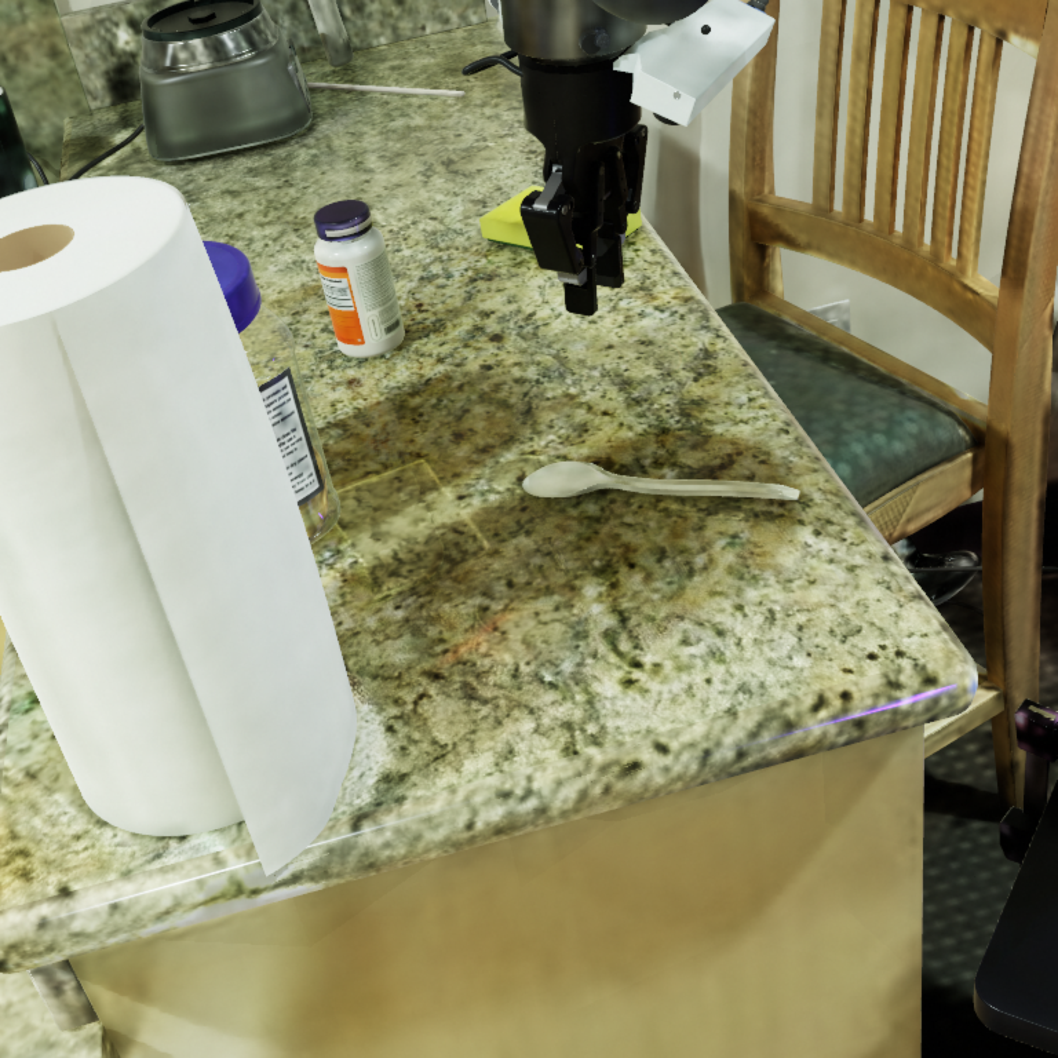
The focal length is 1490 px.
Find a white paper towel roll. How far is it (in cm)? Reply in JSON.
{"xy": [109, 498], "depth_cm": 60.7}
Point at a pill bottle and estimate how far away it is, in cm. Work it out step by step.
Position in the image: (378, 332)
Edges: (347, 239), (374, 356)
Size in pixels = sqrt((374 - 347)^2 + (356 - 239)^2) = 120 px
Physical size ≈ 8.9 cm
Distance = focal length * physical size / size in pixels = 1490 * 8.9 / 120 = 110.5 cm
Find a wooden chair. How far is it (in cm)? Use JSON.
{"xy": [857, 411], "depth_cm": 153.3}
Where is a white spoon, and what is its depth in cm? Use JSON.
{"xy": [582, 474], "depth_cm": 89.6}
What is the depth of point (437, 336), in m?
1.093
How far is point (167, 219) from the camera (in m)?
0.615
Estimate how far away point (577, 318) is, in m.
1.082
